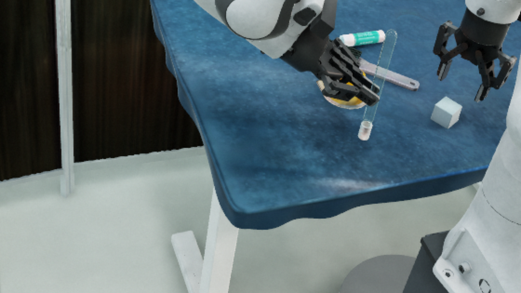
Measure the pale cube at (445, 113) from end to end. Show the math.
True size: about 4.8 cm
Edge pixels: (439, 124), (453, 101)
Size in the image = sqrt((453 - 439)^2 + (124 - 101)^2) = 27 px
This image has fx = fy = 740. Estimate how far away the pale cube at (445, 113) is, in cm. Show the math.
Depth = focal length * true size / size in the image = 740 * 4.8 / 27 = 131.6 cm
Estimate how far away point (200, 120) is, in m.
1.21
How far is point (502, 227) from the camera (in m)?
0.97
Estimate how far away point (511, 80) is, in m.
1.47
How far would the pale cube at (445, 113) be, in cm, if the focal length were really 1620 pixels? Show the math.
Depth = focal length * true size / size in the image = 1620 * 4.8 / 27 = 288.0 cm
